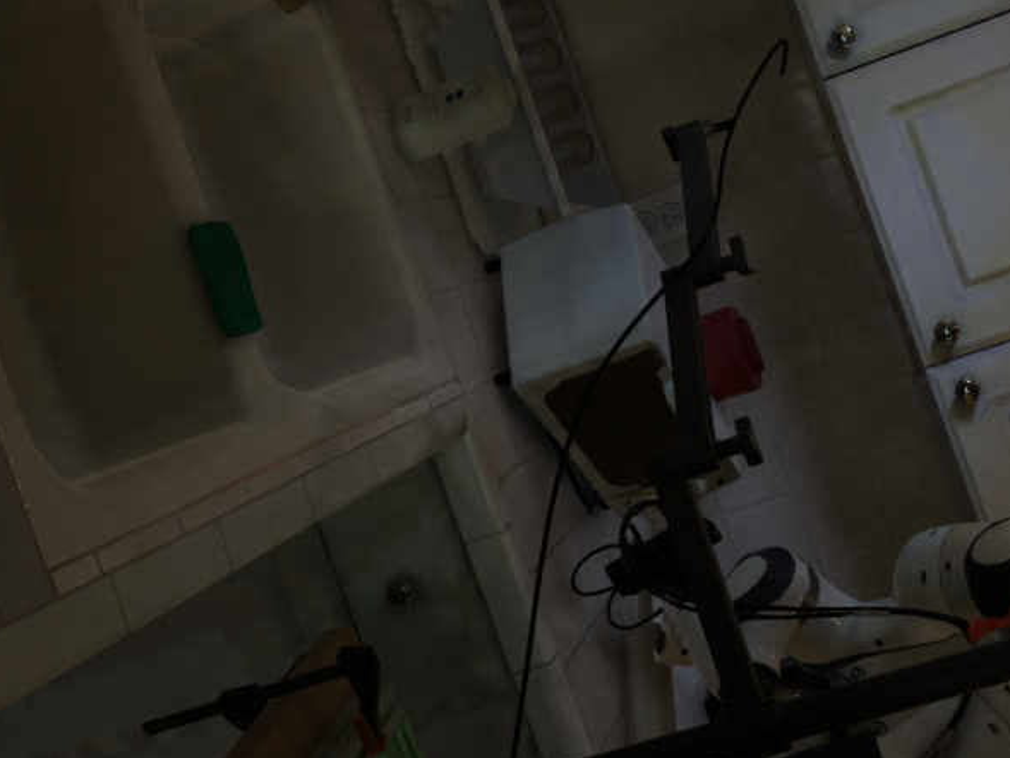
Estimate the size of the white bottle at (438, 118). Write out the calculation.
Real span ≈ 15.2 cm
Endpoints: (394, 136), (515, 89)
Apparent span = √((515 − 394)² + (136 − 89)²) = 130 px
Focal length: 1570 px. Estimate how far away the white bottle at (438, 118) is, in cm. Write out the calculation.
Depth = focal length × real span ÷ apparent span = 1570 × 15.2 ÷ 130 = 183.6 cm
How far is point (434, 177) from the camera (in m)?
1.928
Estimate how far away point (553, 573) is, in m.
1.851
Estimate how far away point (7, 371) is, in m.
1.308
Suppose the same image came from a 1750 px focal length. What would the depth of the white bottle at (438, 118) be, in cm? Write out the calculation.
Depth = focal length × real span ÷ apparent span = 1750 × 15.2 ÷ 130 = 204.6 cm
